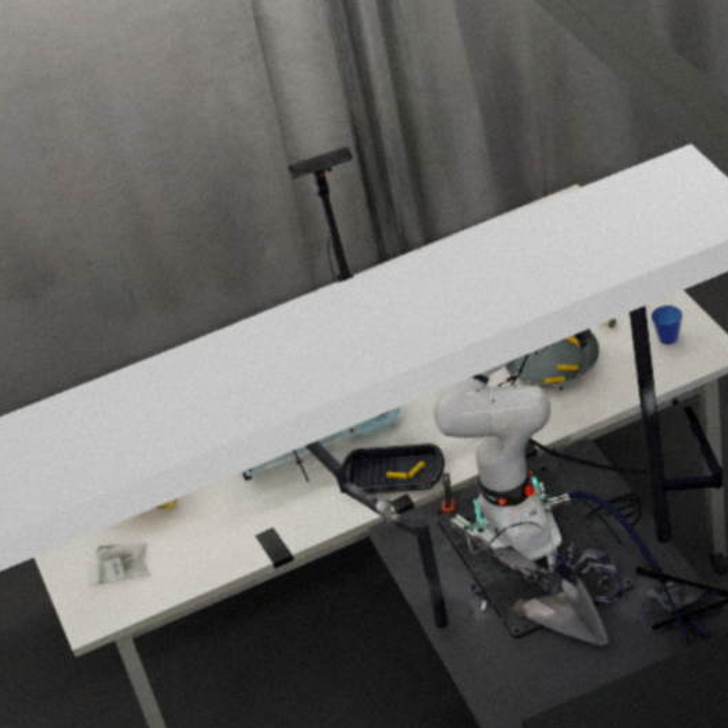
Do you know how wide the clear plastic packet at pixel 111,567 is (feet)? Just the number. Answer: 0.4
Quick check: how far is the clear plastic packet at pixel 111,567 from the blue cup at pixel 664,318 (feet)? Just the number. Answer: 5.1
